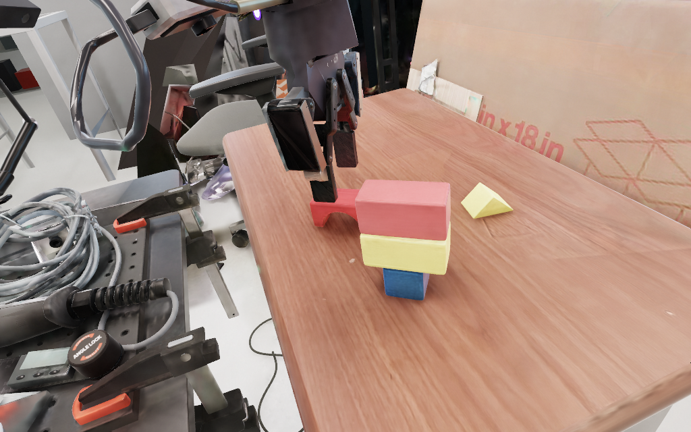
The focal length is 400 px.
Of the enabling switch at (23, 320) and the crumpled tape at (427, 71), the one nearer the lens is the enabling switch.
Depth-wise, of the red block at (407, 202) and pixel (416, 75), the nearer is the red block at (407, 202).
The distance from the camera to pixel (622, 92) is 39 cm.
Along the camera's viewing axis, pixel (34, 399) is 30 cm out.
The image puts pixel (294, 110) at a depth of 27 cm.
